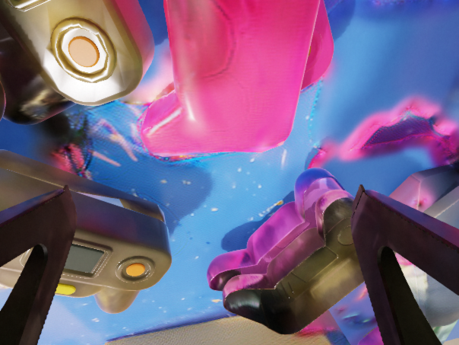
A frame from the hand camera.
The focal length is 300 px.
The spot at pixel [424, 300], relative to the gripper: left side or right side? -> Right.
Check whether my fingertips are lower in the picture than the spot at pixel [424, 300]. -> No.
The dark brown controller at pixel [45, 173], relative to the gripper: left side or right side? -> Left.
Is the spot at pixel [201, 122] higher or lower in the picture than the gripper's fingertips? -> Higher.
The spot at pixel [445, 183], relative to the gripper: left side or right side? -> Right.
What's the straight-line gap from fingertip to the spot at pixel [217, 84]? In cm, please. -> 5.3 centimeters.
